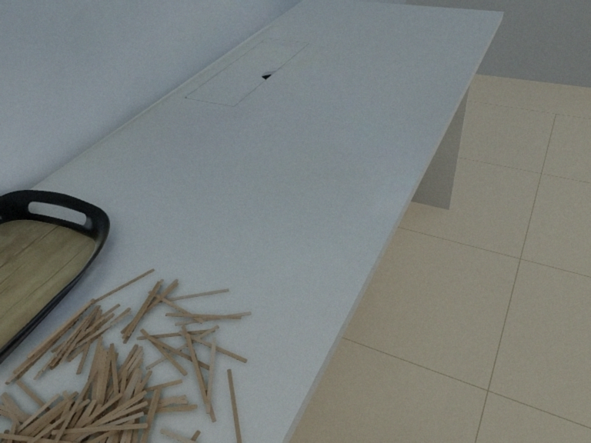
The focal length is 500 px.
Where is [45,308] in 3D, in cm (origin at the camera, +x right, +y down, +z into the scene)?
(-35.9, 12.6, 71.7)

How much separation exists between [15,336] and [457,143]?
5.381 ft

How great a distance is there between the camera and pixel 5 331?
2.324 feet

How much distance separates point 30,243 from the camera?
855 mm

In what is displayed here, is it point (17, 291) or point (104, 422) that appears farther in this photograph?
point (17, 291)

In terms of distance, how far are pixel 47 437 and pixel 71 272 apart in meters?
0.29

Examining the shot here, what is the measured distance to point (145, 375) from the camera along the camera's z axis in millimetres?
628

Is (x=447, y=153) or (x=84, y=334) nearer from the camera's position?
(x=84, y=334)

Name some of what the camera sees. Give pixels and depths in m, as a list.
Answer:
- wooden stick [44, 342]: 0.673 m

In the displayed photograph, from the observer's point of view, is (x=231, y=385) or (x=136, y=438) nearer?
(x=136, y=438)

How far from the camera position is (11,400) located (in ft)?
2.02

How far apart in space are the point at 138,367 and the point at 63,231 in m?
0.35

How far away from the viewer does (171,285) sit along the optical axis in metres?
0.75

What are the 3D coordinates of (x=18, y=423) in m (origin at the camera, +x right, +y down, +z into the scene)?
(-0.329, 0.240, 0.592)

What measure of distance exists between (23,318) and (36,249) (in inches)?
6.08

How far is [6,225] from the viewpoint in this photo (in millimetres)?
898

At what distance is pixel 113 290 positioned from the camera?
75.8 centimetres

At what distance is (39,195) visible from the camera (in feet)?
2.95
